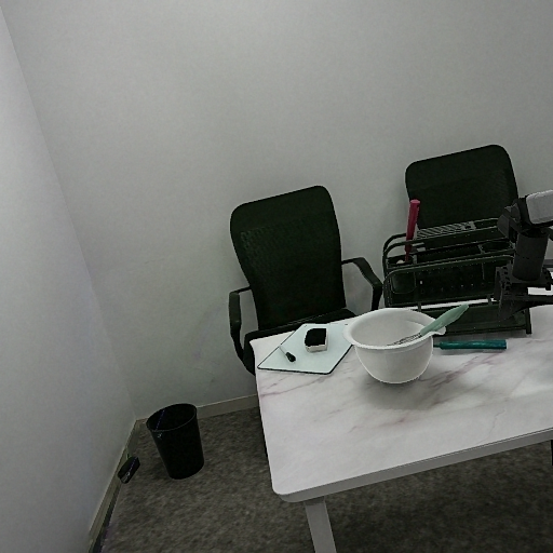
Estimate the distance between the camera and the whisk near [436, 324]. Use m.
That's 1.07 m.
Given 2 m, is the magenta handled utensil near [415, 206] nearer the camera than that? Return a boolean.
true
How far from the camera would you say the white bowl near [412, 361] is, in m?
Around 1.08 m.
